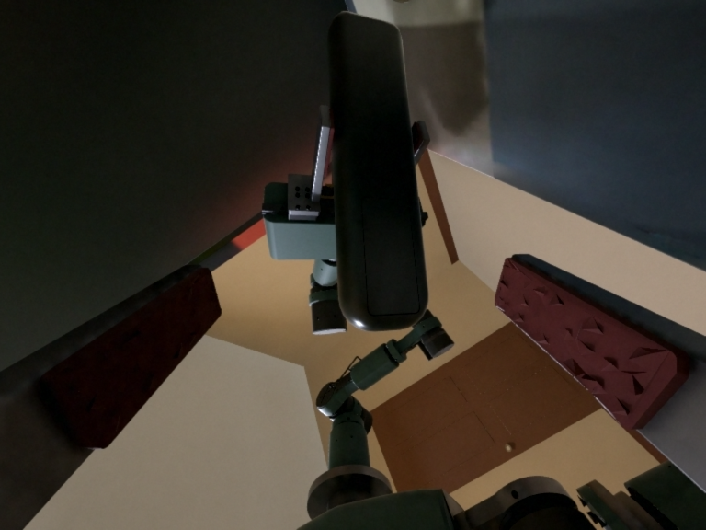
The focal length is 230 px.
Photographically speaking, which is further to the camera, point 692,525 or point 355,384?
point 355,384

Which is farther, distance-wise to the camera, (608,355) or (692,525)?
(692,525)

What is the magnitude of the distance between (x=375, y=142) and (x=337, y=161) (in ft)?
0.081

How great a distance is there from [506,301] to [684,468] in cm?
4.0

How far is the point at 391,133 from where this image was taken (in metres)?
0.139

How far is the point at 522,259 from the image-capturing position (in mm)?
66

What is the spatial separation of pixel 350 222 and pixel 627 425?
0.108m

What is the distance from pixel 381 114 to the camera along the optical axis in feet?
0.461

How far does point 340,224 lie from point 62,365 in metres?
0.107

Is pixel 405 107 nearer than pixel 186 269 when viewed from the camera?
No

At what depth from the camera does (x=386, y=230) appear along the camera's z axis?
4.93 inches

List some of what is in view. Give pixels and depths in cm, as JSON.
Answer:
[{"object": "black remote control", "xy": [359, 53], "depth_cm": 14.7}]

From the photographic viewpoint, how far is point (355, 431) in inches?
21.43

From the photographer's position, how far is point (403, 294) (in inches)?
4.71

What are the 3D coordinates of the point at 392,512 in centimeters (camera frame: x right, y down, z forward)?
(5.7, 34.9, 32.9)

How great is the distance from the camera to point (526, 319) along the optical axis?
0.062 m

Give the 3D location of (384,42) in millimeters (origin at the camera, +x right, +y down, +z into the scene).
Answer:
(21, -147, 154)

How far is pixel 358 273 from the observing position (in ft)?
0.384
